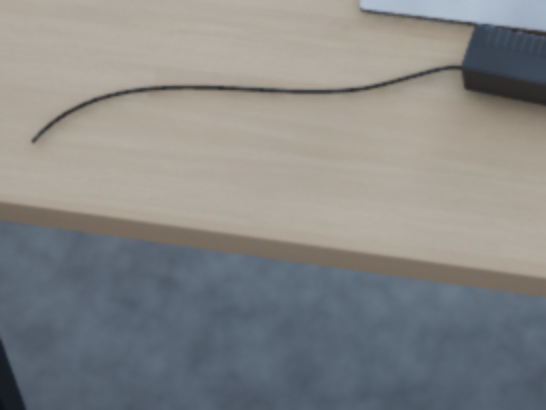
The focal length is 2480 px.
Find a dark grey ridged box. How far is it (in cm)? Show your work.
Position in the image: (519, 69)
Endpoints: (517, 99), (530, 34)
Span in the image = √((530 − 517)² + (99 − 34)²) = 66 px
Real span ≈ 7.0 cm
Distance from the camera = focal length × real span / span in the image = 2480 × 7.0 / 66 = 263.0 cm
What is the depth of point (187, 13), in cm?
267.9
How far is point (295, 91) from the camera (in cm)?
260.7
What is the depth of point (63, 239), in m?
3.399
